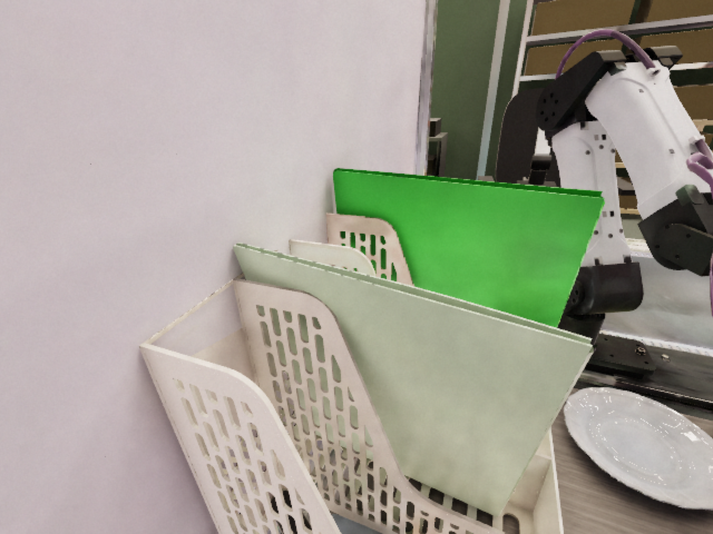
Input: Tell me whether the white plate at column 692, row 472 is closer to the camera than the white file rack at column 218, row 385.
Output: no
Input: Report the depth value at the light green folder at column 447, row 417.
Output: 251 millimetres
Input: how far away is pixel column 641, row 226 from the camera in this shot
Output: 388 millimetres
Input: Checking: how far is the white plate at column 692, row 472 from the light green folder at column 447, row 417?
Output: 348 millimetres
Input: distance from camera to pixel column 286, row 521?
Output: 214 millimetres
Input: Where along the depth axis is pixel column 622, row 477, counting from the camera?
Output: 376 millimetres
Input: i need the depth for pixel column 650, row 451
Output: 416 millimetres
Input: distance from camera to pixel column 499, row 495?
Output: 306 millimetres
